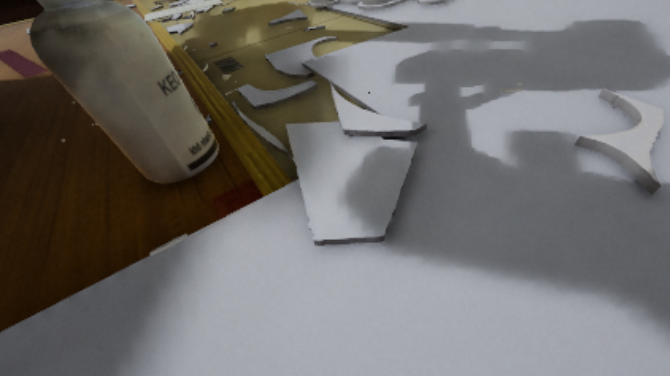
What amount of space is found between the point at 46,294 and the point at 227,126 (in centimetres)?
14.9

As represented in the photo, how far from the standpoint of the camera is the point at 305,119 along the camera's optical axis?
0.760 feet

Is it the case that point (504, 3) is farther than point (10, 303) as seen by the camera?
Yes

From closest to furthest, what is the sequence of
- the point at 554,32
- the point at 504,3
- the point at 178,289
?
the point at 178,289, the point at 554,32, the point at 504,3

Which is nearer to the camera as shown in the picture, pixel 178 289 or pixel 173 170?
pixel 178 289

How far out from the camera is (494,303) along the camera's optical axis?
103 millimetres

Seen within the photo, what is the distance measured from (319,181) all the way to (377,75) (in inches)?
5.71

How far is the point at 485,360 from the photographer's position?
3.61 inches

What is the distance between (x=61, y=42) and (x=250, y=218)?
0.386 ft

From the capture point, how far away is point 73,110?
0.32m

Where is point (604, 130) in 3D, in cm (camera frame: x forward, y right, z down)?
(15.9, 16.3, -3.5)

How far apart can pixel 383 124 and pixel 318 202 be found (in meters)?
0.07

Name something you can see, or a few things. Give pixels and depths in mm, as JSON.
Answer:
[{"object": "pink plastic ruler", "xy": [23, 67], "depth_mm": 474}, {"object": "white glue bottle", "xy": [94, 48], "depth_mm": 135}, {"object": "white foam offcut", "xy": [361, 184], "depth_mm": 149}]

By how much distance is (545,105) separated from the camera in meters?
0.18

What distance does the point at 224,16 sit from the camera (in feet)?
1.87

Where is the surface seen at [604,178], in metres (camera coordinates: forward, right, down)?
(0.135, 0.137, -0.005)

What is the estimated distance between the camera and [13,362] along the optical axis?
4.70 inches

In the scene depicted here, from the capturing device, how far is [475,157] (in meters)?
0.16
